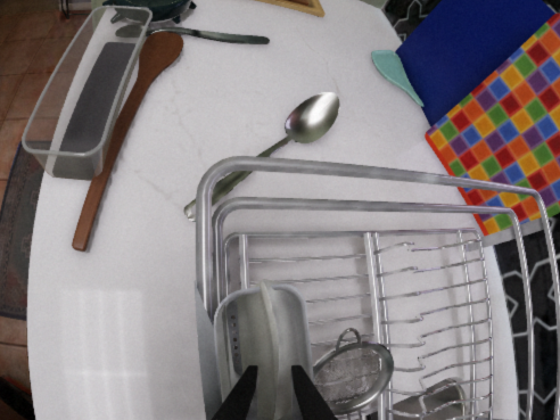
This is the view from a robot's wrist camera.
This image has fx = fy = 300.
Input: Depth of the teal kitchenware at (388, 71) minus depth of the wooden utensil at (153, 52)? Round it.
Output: About 7 inches.
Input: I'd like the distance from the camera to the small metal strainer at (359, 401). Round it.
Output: About 9 inches.
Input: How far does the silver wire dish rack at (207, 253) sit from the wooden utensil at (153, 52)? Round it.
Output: About 12 inches.
